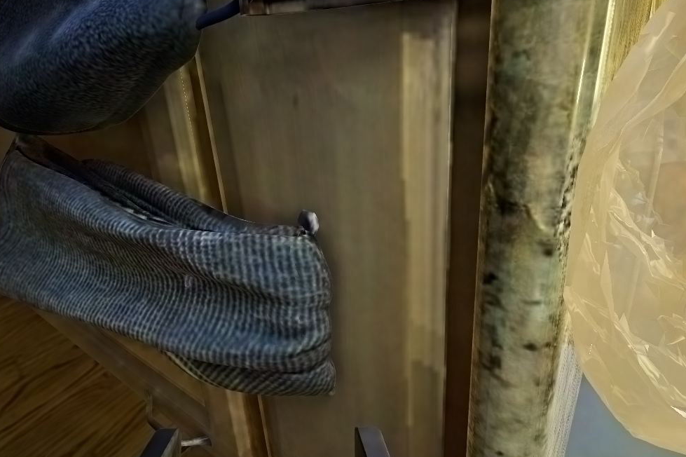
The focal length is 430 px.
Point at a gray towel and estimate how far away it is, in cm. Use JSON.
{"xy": [141, 260], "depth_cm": 25.5}
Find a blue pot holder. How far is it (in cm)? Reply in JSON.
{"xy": [64, 67], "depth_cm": 23.0}
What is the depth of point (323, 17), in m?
0.180
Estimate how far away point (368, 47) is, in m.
0.172
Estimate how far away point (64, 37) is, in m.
0.227
